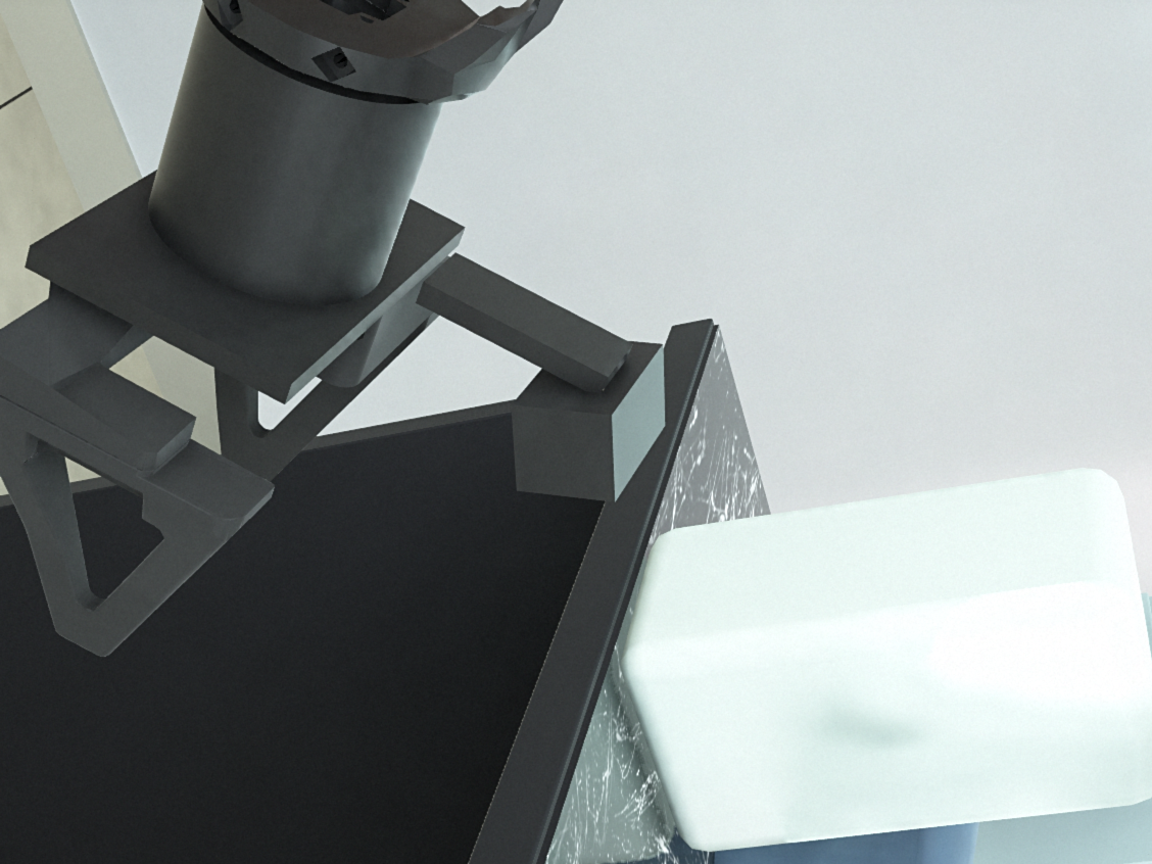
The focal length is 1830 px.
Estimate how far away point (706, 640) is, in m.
0.782
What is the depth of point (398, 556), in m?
1.195
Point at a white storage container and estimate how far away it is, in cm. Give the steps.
Position in the image: (854, 712)
Opposite edges: (634, 706), (1146, 630)
Size in pixels = √((1146 − 634)² + (706 − 630)²) = 518 px
Physical size ≈ 21.8 cm
Distance = focal length × physical size / size in pixels = 1830 × 21.8 / 518 = 77.0 cm
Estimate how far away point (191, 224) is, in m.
0.412
